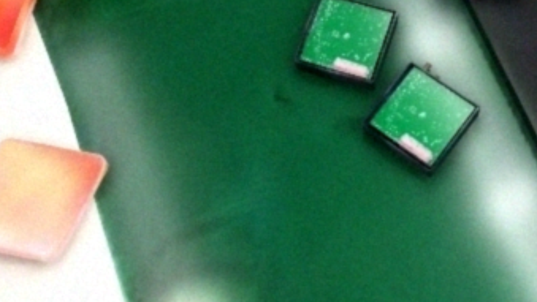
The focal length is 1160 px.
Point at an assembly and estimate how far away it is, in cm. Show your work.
Position in the image: (392, 26)
Edge pixels: (305, 28), (387, 51)
Span in pixels = sqrt((387 - 305)^2 + (51 - 28)^2) = 85 px
True span ≈ 11.9 cm
Distance = focal length * true span / span in pixels = 1160 * 11.9 / 85 = 162.4 cm
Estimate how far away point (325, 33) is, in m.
1.536
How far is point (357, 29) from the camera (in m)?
1.538
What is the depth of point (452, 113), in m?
1.493
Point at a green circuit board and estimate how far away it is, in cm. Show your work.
Position in the image: (354, 26)
Edge pixels: (312, 25), (381, 47)
Span in pixels = sqrt((381 - 312)^2 + (47 - 25)^2) = 72 px
True span ≈ 9.8 cm
Distance = focal length * true span / span in pixels = 1160 * 9.8 / 72 = 157.9 cm
